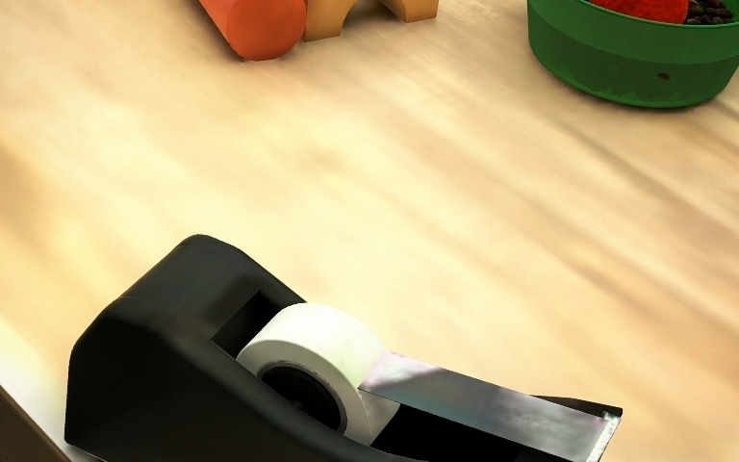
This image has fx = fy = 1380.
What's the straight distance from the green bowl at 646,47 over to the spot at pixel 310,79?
14.7 cm.
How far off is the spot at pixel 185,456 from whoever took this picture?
39.7 cm.
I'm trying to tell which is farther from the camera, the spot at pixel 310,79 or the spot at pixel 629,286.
The spot at pixel 310,79.
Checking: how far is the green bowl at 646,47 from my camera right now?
59.5 cm.
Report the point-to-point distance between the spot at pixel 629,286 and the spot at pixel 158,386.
20.6 cm.
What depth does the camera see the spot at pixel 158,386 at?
38.8 cm.
